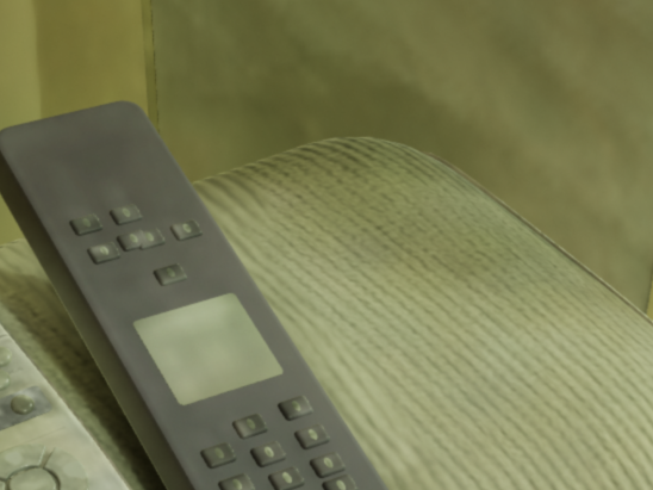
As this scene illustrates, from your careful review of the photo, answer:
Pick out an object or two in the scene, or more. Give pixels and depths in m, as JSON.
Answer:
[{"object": "dark grey remote control", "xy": [217, 413], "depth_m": 0.495}]

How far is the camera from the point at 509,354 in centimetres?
55.9

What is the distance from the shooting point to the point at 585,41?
2.142 ft

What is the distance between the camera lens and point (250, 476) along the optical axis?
483mm

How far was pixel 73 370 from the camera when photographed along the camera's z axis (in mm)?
536

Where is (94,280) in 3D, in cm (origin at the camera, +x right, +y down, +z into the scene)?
(-6.6, 1.0, 51.6)

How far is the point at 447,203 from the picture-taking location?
2.035 ft

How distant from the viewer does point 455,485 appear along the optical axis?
519mm

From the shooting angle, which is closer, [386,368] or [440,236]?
[386,368]

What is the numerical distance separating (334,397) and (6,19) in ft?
1.920

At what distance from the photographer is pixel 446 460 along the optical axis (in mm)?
524

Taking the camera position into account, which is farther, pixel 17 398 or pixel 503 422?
pixel 503 422

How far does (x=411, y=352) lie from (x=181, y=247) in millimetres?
78

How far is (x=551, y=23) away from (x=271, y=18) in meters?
0.212

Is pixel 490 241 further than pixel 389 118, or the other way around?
pixel 389 118

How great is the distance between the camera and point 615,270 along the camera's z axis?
2.261 feet

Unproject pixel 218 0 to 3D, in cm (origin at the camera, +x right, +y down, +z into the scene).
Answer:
(-5.2, -11.9, 88.7)

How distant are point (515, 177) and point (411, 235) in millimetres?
132
